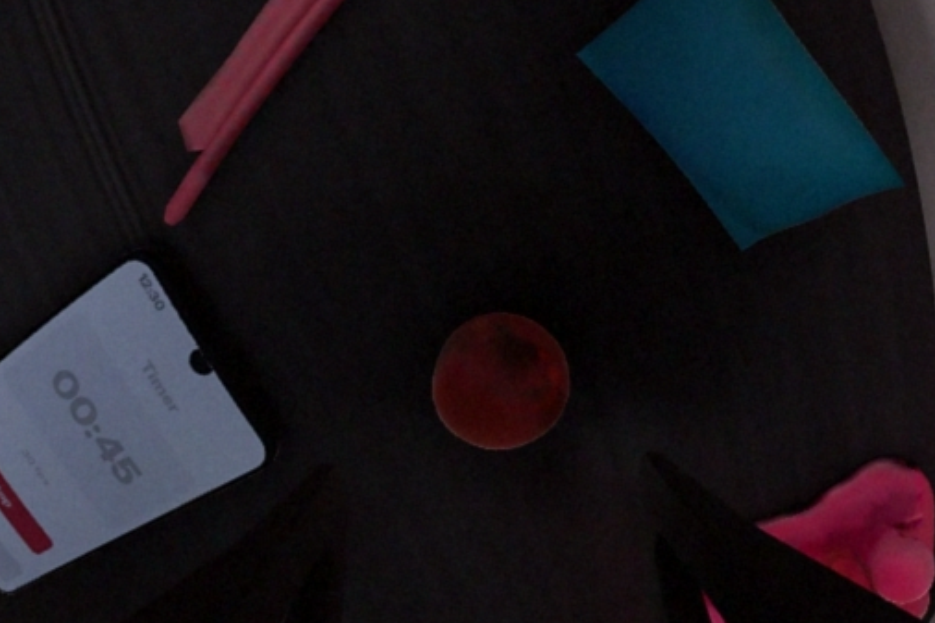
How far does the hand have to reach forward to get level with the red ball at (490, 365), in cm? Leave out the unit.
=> 3.4
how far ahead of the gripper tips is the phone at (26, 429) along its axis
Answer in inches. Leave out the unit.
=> 1.8
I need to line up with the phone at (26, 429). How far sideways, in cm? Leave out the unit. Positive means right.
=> -14.0
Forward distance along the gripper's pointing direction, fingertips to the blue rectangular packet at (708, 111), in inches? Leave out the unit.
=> 1.6
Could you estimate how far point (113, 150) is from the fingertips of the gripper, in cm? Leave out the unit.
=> 12.9
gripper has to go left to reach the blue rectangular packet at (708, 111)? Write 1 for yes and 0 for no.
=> 0
